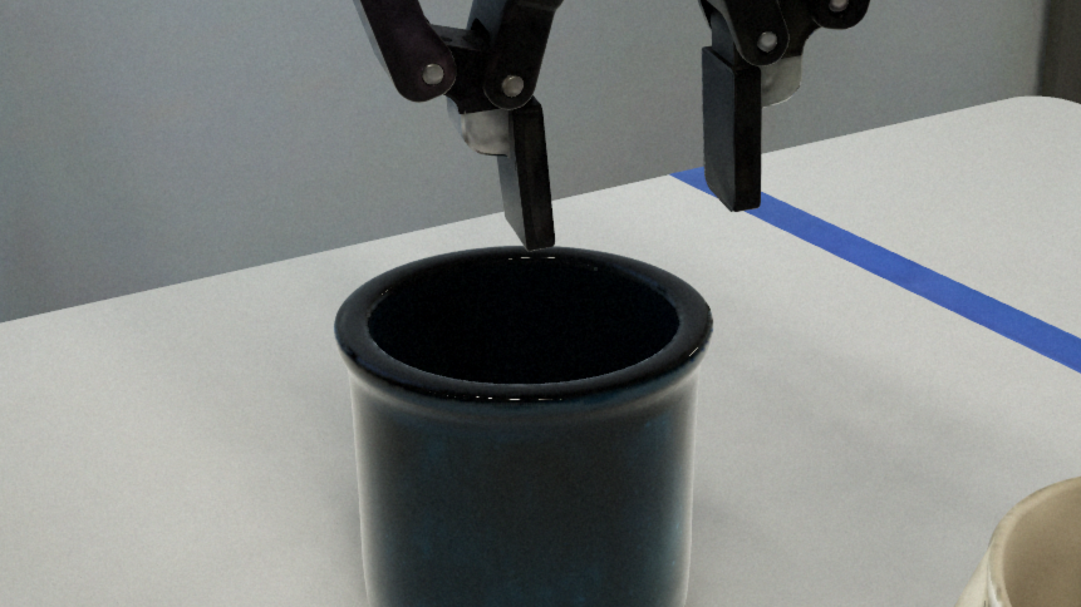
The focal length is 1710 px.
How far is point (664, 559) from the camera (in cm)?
46.9
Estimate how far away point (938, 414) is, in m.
0.611
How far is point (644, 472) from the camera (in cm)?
44.9
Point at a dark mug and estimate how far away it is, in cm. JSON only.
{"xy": [512, 360], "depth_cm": 52.1}
